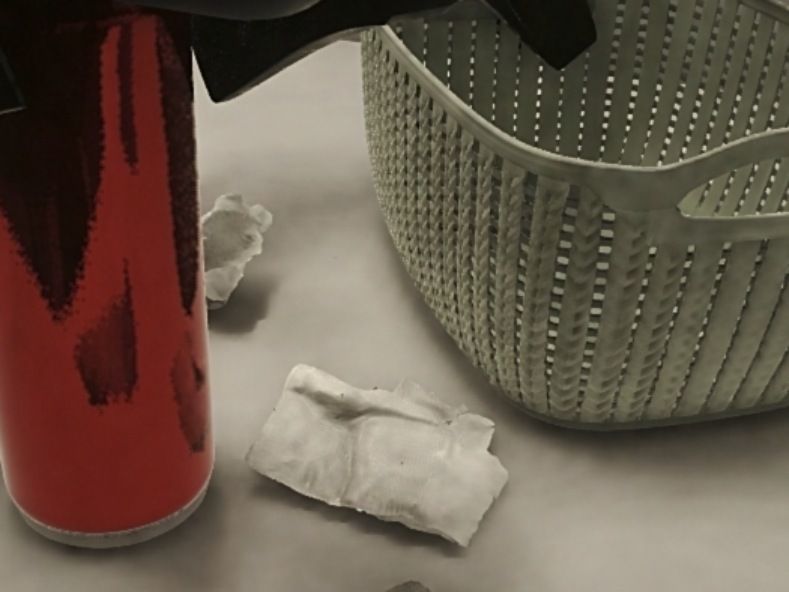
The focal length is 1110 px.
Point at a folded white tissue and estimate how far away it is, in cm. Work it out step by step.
Position in the image: (305, 447)
Endpoints: (276, 406), (500, 490)
Apparent size = √((500 − 276)² + (490 − 406)²) = 239 px
True size ≈ 6.9 cm
Depth = focal length × true size / apparent size = 1110 × 6.9 / 239 = 32.0 cm
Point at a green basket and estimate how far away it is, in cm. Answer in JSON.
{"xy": [637, 257], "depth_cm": 29.0}
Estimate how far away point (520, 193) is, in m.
0.292
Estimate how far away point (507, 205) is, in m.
0.297
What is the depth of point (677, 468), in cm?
32.8
